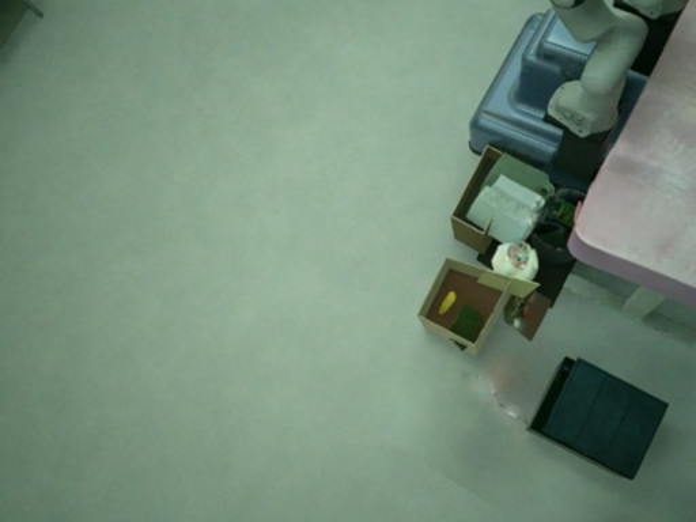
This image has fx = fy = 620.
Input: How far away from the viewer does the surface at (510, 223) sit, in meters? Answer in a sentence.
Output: It's about 2.47 m away.
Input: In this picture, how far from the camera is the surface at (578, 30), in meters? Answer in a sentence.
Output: I'd estimate 1.67 m.
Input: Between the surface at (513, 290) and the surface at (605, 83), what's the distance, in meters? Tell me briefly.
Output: Roughly 1.01 m in a straight line.
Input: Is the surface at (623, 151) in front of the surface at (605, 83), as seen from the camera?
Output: no
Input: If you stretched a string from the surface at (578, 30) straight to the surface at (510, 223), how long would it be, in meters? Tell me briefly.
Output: Somewhere around 0.94 m.
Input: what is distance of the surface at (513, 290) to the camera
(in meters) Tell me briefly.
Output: 2.51 m or so.
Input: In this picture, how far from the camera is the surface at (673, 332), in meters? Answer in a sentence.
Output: I'd estimate 2.50 m.
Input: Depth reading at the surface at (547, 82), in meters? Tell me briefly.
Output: Close to 2.32 m.
